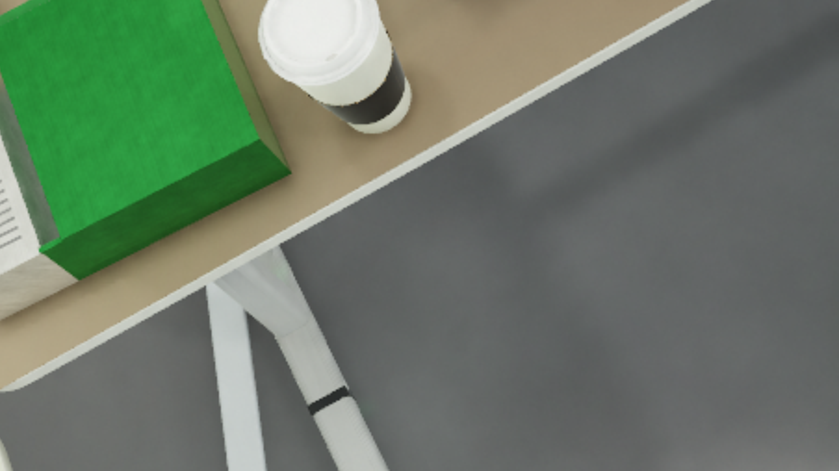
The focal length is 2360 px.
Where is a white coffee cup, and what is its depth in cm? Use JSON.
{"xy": [377, 97], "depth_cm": 183.8}
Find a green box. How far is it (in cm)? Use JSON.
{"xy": [38, 154], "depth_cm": 192.5}
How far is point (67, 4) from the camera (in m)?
1.97
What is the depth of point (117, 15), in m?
1.94
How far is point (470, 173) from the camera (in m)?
2.84
